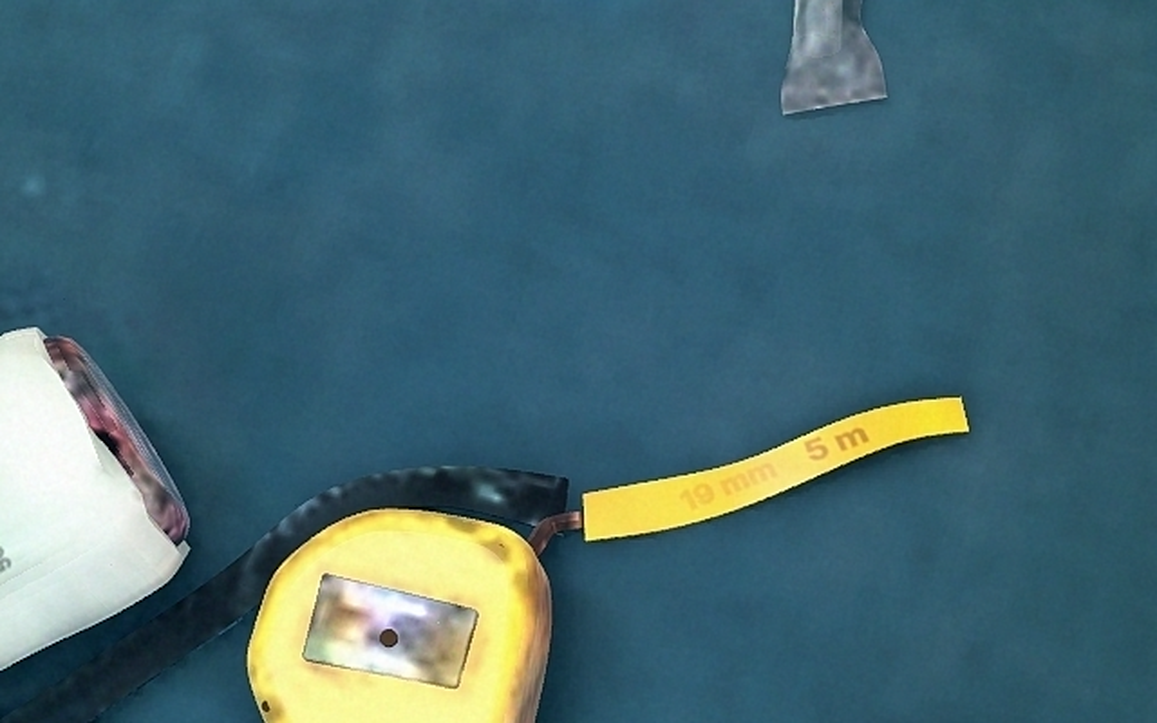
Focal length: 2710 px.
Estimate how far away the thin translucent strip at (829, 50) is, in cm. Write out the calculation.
True size: about 2.0 cm
Opposite edges: (788, 57), (872, 43)
Apparent size = sqrt((872 - 788)^2 + (57 - 43)^2) = 85 px
Distance = focal length * true size / apparent size = 2710 * 2.0 / 85 = 63.8 cm
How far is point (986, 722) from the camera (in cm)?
57.6
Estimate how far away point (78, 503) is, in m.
0.561
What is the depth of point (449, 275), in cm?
63.1
